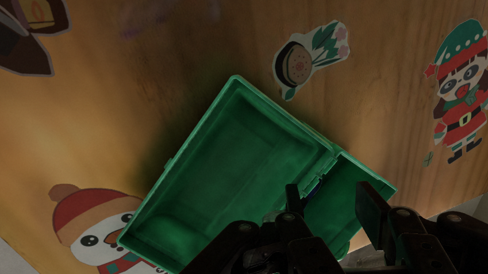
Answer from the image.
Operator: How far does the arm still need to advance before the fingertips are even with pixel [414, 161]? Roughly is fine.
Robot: 14cm.
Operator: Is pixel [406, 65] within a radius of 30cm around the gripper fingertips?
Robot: Yes
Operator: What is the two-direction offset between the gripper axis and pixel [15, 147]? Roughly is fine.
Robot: The offset is 18cm left and 3cm up.
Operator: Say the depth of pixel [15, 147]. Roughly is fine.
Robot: It's 17cm away.
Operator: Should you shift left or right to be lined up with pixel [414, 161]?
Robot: Right, judging by the image.
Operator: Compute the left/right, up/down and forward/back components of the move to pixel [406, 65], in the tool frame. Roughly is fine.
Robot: Go 8cm right, 7cm up and 10cm forward.
